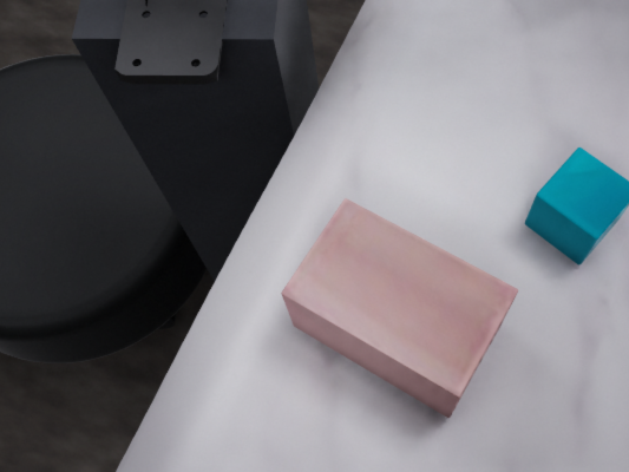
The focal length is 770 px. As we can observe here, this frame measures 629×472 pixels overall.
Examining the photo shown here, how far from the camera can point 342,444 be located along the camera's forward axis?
40.1 centimetres

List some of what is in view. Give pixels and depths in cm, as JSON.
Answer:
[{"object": "light pink box", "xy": [378, 321], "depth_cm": 36.6}, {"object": "teal cube", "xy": [597, 205], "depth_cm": 39.8}]

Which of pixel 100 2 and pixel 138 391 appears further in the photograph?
pixel 138 391

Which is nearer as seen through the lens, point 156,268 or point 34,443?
point 156,268

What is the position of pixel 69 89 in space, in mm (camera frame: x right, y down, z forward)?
(-361, -216, 1134)

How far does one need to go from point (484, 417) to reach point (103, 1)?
377 millimetres

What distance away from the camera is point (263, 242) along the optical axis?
1.521ft

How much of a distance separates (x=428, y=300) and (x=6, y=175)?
873mm

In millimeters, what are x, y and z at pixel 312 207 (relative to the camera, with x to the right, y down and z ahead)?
(-1, -17, 461)

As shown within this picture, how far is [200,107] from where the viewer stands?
59.7cm

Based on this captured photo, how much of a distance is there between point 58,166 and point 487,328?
33.72 inches

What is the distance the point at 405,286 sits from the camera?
37.2 centimetres

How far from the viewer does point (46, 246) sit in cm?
103.3

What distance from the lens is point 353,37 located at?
0.534 meters

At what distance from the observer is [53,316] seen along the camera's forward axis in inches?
39.06

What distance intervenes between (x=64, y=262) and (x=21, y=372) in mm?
272

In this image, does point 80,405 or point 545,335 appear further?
point 80,405

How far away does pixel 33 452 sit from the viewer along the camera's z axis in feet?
3.735
